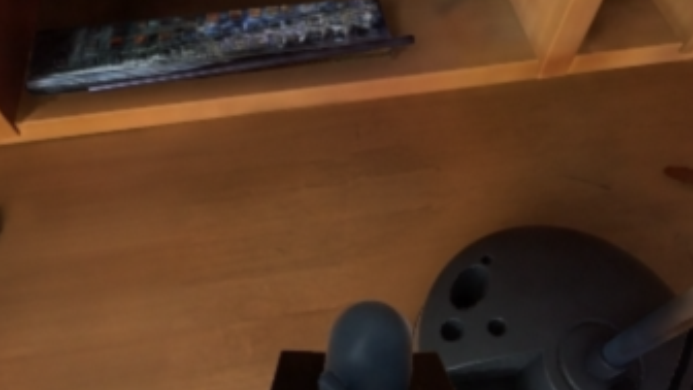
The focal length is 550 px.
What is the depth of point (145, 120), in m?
0.273
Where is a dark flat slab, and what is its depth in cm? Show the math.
Pixel: (48, 71)
Endpoints: (29, 65), (387, 29)
Apparent size = sqrt((387 - 29)^2 + (65 - 29)^2) = 360 px
Actual size ≈ 17.6 cm
Depth = focal length * actual size / apparent size = 550 * 17.6 / 360 = 26.9 cm
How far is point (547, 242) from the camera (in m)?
0.333
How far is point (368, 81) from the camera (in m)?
0.275
